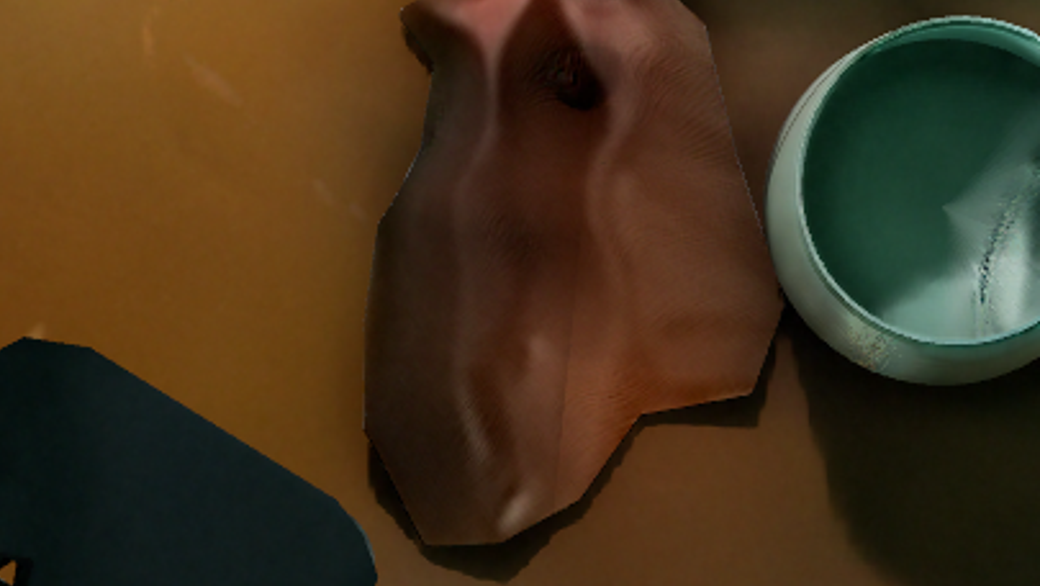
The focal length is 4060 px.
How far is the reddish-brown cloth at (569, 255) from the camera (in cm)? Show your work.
Real span ~ 6.9 cm
Endpoints: (372, 255), (770, 255)
Apparent span = 770 - 372 = 398 px
Distance from the camera = focal length * real span / apparent span = 4060 * 6.9 / 398 = 70.4 cm
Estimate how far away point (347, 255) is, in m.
0.713
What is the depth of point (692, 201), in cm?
70.7
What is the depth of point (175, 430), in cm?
41.9
